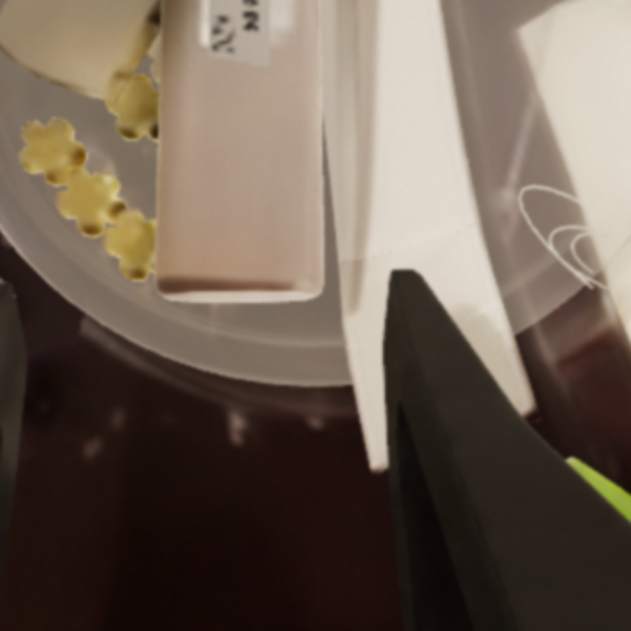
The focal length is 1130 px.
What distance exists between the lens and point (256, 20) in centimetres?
15.7

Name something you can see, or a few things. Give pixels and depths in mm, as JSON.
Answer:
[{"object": "gold flower charm", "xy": [83, 200], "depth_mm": 166}]

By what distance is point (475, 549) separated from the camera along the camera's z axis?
0.088 m

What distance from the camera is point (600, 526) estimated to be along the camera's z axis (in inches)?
3.40

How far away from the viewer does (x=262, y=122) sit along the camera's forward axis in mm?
155

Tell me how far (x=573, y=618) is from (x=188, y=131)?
0.317 feet

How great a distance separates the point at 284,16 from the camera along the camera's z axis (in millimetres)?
158

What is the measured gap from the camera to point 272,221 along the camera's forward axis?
0.153m

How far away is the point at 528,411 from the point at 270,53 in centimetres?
6.0

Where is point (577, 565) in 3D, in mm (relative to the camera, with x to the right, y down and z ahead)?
(18, 17, 82)

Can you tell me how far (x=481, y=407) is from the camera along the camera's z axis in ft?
0.331

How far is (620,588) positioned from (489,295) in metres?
0.084

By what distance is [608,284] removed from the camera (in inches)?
6.87

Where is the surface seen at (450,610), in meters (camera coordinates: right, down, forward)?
(0.014, 0.030, 0.118)
